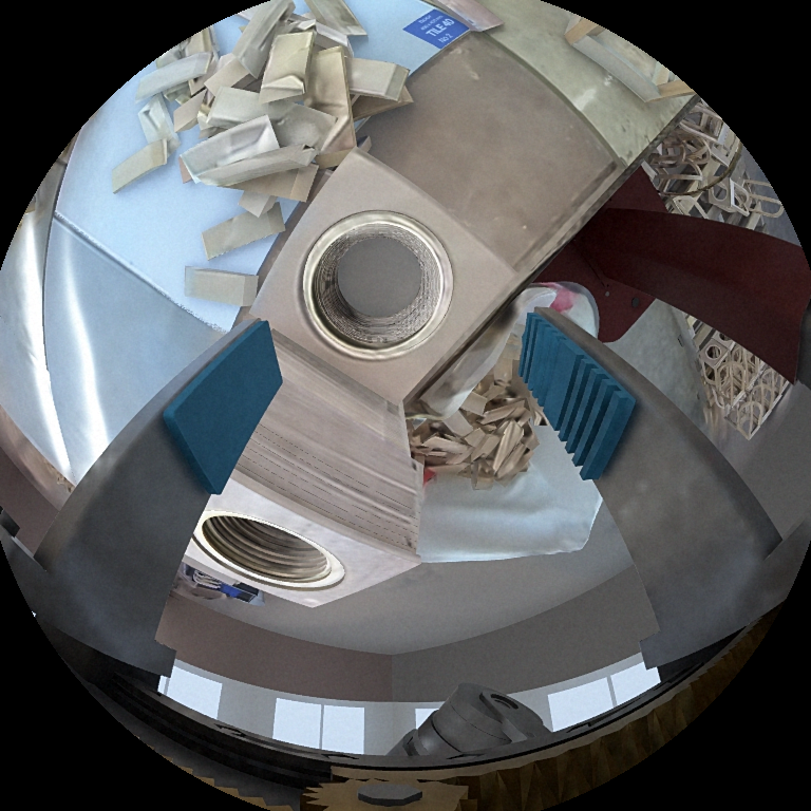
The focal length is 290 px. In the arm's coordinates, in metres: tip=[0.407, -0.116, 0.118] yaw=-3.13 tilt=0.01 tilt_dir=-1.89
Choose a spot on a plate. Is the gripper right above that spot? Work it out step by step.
Plate: at (368, 507)
Spot straight below the gripper: (398, 263)
Error right in the picture: about -0.019 m
Error up in the picture: about -0.088 m
Picture right, in the arm's axes = (cos(yaw), sin(yaw)) = (cos(-3.13), sin(-3.13)) = (-1.000, -0.012)
Picture up, in the arm's axes = (-sin(yaw), cos(yaw)) = (0.012, -1.000)
Move = error right * picture right + error up * picture up = -0.019 * (-1.000, -0.012) + (-0.088) * (0.012, -1.000) = (0.018, 0.088) m
New position = tip + move = (0.407, -0.116) + (0.018, 0.088) = (0.425, -0.028) m
Distance to move = sqrt(0.018^2 + 0.088^2) = 0.090 m
Lined up (within 0.02 m)? 0.090 >= 0.02, so no
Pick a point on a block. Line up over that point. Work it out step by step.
Block: at (377, 80)
Spot straight below the gripper: (398, 263)
Error right in the picture: about -0.009 m
Error up in the picture: about 0.152 m
Picture right, in the arm's axes = (cos(yaw), sin(yaw)) = (cos(-3.13), sin(-3.13)) = (-1.000, -0.012)
Picture up, in the arm's axes = (-sin(yaw), cos(yaw)) = (0.012, -1.000)
Move = error right * picture right + error up * picture up = -0.009 * (-1.000, -0.012) + 0.152 * (0.012, -1.000) = (0.011, -0.152) m
New position = tip + move = (0.407, -0.116) + (0.011, -0.152) = (0.418, -0.268) m
Distance to move = sqrt(0.011^2 + (-0.152)^2) = 0.152 m
Lined up before moving (within 0.02 m)? 0.152 >= 0.02, so no
